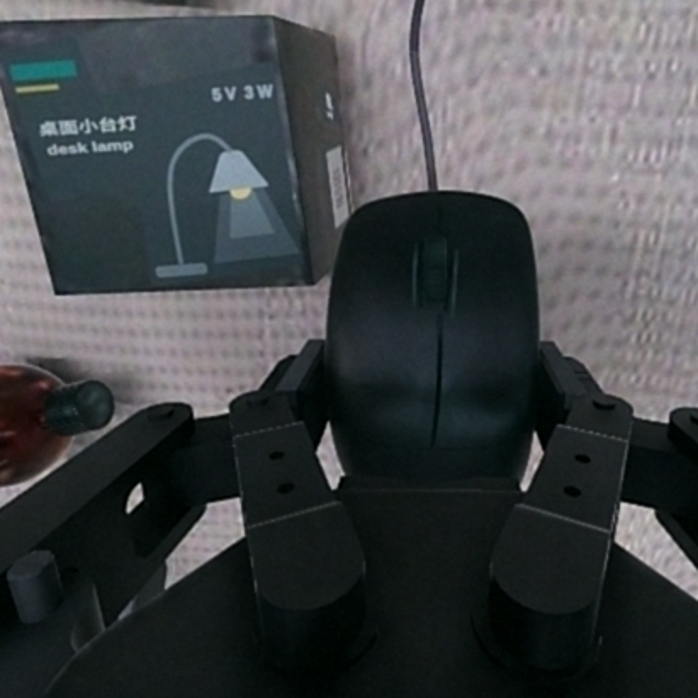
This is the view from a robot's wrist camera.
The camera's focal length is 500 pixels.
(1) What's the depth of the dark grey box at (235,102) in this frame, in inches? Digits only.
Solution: 7.3
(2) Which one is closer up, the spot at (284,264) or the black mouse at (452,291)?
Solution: black mouse at (452,291)
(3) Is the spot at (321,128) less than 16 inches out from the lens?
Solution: Yes.
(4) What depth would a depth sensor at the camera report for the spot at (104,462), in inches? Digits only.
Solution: 3.8
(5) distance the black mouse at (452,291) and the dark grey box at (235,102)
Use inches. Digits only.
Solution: 4.7
